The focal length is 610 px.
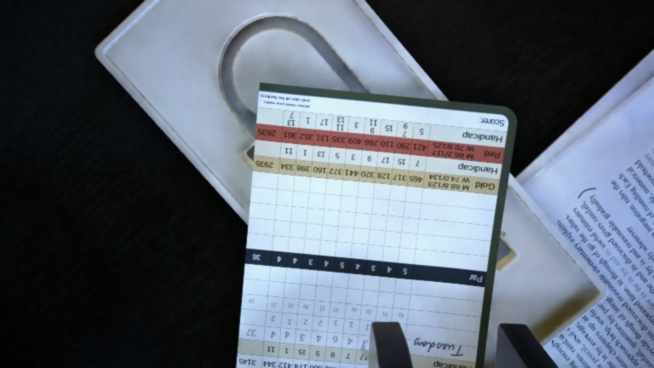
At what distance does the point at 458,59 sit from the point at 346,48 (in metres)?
0.049

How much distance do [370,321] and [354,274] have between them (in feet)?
0.067

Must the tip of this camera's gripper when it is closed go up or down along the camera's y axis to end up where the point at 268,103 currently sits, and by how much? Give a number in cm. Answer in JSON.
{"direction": "up", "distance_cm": 7.7}

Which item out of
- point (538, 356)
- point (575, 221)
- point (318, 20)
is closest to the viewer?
point (538, 356)

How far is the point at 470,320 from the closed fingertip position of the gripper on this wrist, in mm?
86

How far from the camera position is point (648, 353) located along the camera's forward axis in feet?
0.865

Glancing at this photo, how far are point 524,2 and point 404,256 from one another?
0.113 metres

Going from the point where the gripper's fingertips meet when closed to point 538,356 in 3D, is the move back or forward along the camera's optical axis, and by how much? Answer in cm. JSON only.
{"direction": "back", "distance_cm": 2.2}

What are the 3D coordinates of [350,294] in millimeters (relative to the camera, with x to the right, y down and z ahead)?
(9, 44, 247)

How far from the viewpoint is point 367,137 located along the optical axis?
23.8cm

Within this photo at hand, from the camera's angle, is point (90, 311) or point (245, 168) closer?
point (245, 168)

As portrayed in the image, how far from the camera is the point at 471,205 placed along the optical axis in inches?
9.48

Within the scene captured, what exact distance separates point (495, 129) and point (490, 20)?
0.047 meters

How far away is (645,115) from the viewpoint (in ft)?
0.819

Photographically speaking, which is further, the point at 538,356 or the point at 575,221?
the point at 575,221

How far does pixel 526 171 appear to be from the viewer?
10.03 inches

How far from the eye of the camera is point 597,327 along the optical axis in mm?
263

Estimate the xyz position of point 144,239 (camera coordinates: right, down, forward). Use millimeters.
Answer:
(-79, 24, 266)

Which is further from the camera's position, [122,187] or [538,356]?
[122,187]

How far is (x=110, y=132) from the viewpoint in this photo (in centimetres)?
25.9

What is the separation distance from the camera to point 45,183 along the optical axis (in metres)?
0.263

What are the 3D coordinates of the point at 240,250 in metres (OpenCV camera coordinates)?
(-0.037, 0.029, 0.265)

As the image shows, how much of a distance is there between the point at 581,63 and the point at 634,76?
22mm

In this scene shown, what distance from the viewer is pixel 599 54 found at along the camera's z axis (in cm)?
25.0

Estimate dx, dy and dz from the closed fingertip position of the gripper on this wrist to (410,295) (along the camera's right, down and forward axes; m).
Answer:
(0.002, -0.002, 0.082)

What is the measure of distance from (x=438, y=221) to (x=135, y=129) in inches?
5.17

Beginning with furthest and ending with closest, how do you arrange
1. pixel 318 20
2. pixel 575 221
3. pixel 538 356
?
pixel 575 221
pixel 318 20
pixel 538 356
